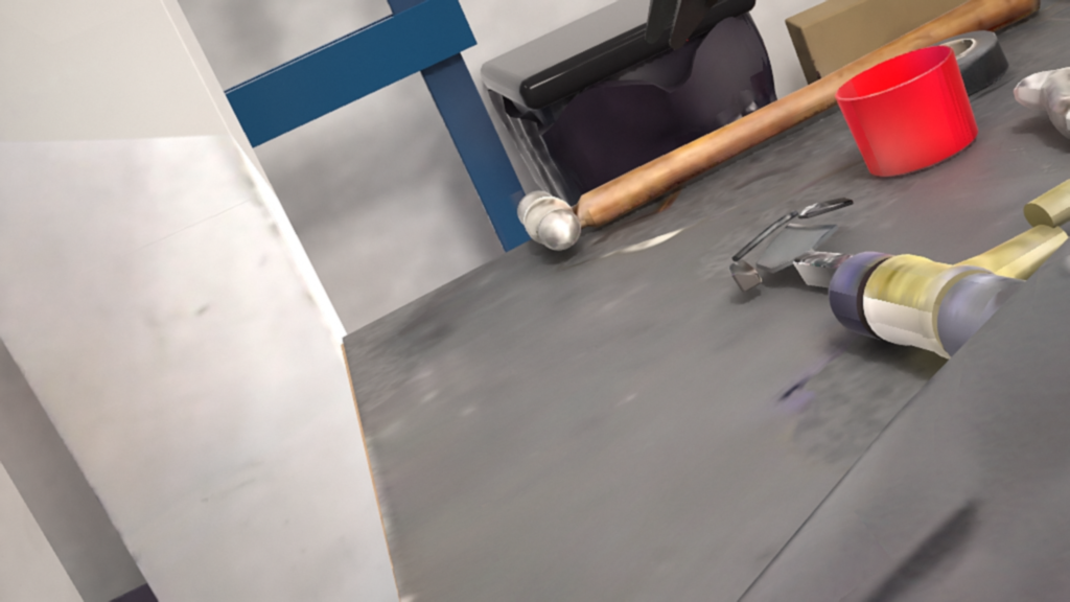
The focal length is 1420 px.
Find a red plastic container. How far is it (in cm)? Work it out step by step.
Position in the image: (891, 134)
Endpoints: (853, 136), (965, 89)
Size in the image = √((965 − 853)² + (136 − 89)²) = 121 px
Actual size ≈ 5.5 cm
Distance = focal length × actual size ÷ size in the image = 1420 × 5.5 ÷ 121 = 64.5 cm
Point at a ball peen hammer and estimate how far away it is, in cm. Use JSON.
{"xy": [791, 112], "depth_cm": 81.4}
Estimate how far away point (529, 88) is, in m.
2.39
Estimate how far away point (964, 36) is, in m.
0.77
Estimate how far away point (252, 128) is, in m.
2.38
